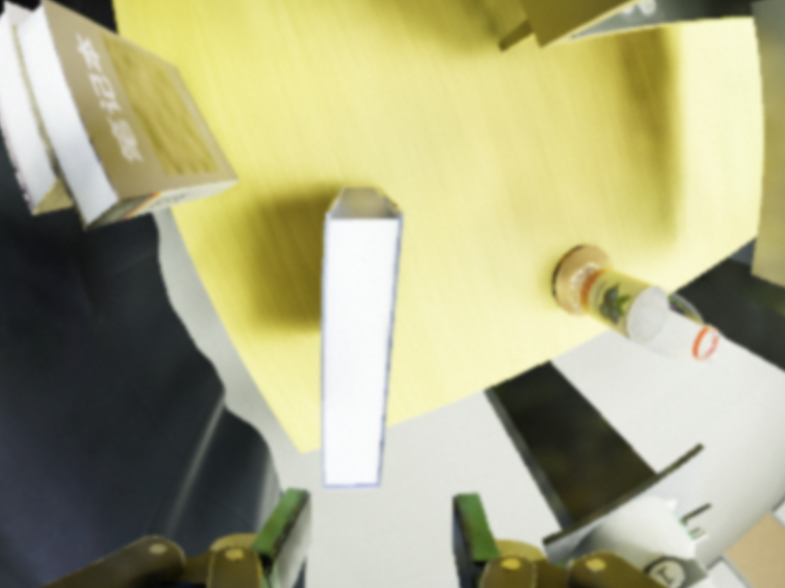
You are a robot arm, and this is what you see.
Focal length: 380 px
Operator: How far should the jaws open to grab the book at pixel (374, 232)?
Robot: 35 millimeters
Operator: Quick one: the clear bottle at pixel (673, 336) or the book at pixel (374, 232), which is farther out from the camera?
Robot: the clear bottle
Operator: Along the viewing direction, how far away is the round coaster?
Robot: 450 millimeters
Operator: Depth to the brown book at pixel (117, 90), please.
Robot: 195 millimeters
